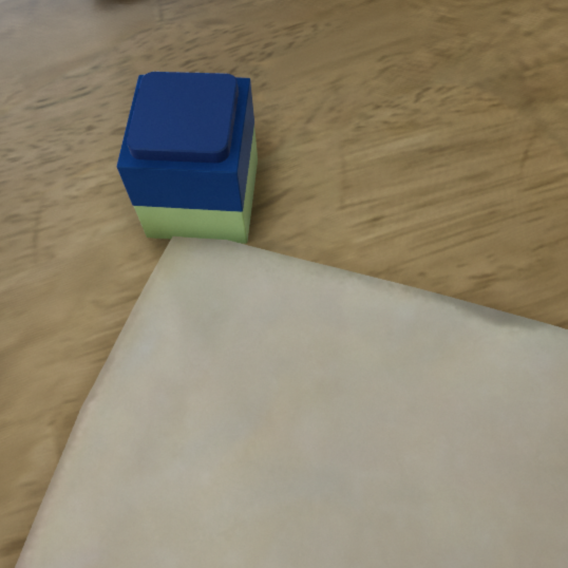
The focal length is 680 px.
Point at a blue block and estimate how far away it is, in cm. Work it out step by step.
Location: (180, 163)
Endpoints: (181, 209), (189, 73)
Apparent size = sqrt((189 - 181)^2 + (209 - 73)^2) = 136 px
Actual size ≈ 3.7 cm
Depth = focal length * actual size / apparent size = 680 * 3.7 / 136 = 18.5 cm
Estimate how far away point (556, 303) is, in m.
0.19
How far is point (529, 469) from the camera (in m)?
0.17
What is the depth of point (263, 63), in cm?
24.1
